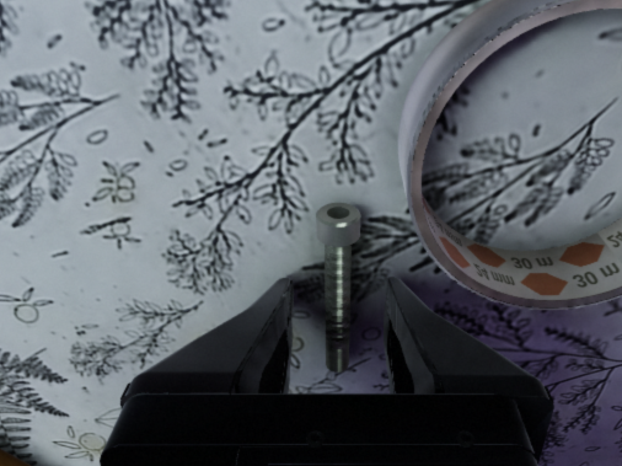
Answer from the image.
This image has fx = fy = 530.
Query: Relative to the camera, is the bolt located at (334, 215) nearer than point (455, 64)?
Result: No.
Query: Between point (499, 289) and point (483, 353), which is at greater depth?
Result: point (499, 289)
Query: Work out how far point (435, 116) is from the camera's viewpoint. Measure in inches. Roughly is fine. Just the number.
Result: 5
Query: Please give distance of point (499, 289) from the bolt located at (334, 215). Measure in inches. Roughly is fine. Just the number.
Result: 2
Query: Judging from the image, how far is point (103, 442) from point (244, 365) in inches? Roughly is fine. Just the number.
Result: 6
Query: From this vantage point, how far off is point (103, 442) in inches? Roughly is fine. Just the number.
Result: 9
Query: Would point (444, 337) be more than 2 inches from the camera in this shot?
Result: Yes.
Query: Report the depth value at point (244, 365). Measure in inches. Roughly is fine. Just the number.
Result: 4
